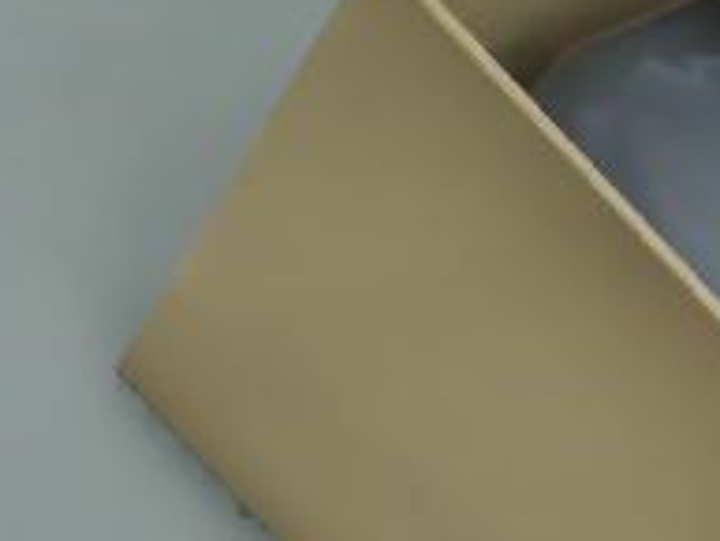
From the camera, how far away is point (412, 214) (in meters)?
0.88

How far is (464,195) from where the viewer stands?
872 millimetres

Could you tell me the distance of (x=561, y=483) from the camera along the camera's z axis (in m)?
0.87

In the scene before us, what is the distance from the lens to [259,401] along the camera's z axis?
35.65 inches

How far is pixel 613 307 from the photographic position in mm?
859

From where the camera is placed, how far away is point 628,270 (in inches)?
33.70

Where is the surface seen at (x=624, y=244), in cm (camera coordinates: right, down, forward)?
(3.7, -0.4, 85.5)

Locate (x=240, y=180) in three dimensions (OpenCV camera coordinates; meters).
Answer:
(-0.018, -0.013, 0.898)

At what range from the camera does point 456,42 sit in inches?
34.11

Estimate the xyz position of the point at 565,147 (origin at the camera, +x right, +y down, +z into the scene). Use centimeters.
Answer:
(2.9, -1.8, 85.9)

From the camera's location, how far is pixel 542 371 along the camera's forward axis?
87.0 cm

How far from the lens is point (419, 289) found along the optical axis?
0.88 meters
